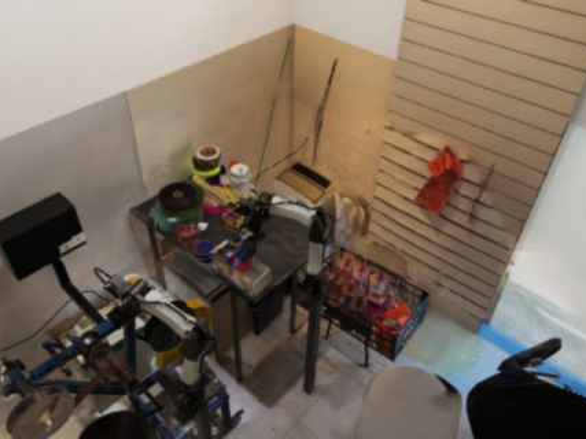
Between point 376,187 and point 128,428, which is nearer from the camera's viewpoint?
point 128,428

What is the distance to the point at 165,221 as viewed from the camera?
2.464 metres

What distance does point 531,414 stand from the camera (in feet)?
7.708

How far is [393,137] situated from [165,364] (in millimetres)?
1691

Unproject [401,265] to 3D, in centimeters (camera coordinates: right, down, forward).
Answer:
(60.4, 25.6, 284.6)

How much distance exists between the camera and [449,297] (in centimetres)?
317.4

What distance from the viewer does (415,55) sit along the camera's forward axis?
2.512 meters

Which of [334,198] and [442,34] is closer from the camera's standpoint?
[442,34]

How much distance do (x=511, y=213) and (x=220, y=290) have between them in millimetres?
1555

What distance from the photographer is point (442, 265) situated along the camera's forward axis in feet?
10.084

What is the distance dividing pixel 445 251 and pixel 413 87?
993mm

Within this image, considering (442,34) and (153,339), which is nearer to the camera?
(153,339)

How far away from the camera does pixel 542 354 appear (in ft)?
7.962

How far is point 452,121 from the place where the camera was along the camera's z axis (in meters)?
2.553

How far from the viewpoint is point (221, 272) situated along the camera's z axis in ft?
7.634

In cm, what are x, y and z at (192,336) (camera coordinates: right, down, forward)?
(-30.9, 36.2, 158.0)

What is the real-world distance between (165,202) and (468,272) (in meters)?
1.754
